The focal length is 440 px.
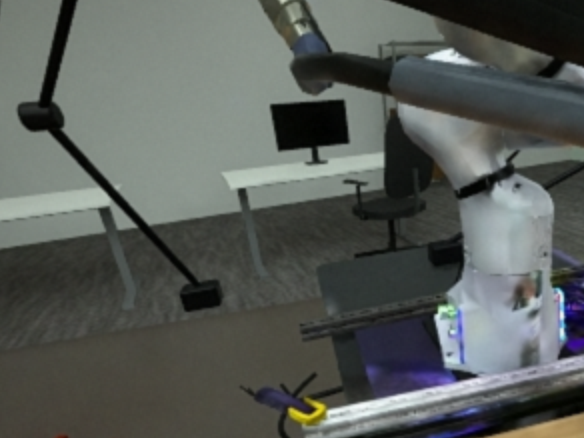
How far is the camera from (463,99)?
0.047 m

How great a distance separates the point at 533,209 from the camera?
1.461ft

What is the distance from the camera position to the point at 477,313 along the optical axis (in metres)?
0.502

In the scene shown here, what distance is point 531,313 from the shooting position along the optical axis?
47.0cm

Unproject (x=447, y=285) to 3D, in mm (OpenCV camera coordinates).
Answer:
(332, 140, 846)

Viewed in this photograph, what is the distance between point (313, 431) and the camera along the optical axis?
46.9cm

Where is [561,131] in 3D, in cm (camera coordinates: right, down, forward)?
(2.6, -0.8, 3.9)

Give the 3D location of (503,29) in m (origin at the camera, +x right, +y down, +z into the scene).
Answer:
(0.021, -0.018, 0.042)

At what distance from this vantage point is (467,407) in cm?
45.8

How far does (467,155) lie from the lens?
462 mm

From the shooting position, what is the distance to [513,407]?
0.452 metres

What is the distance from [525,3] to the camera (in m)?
0.039
